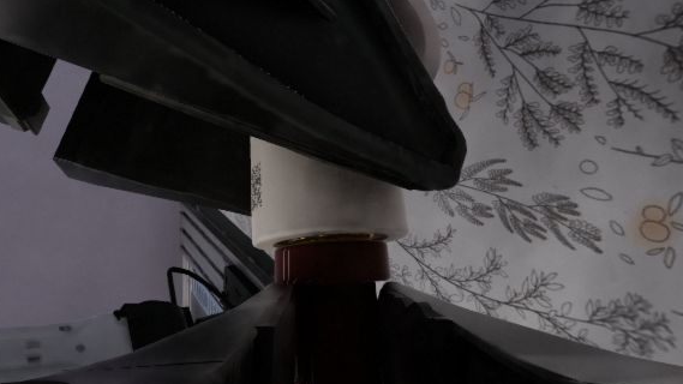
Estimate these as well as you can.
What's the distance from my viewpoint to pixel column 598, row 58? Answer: 0.169 meters
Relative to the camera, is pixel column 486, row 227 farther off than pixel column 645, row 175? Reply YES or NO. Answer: YES
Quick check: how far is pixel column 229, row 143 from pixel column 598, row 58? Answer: 0.149 meters
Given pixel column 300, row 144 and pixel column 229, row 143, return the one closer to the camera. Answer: Pixel column 300, row 144
